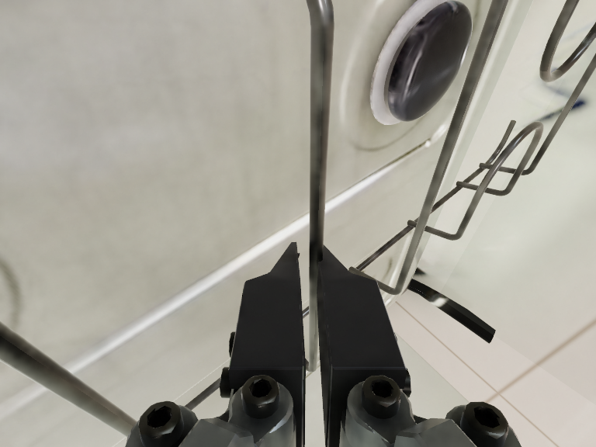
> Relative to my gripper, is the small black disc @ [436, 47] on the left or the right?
right
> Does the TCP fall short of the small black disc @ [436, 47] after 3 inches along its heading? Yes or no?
Yes.
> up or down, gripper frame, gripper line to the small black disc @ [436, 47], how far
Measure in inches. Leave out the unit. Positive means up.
+2.4
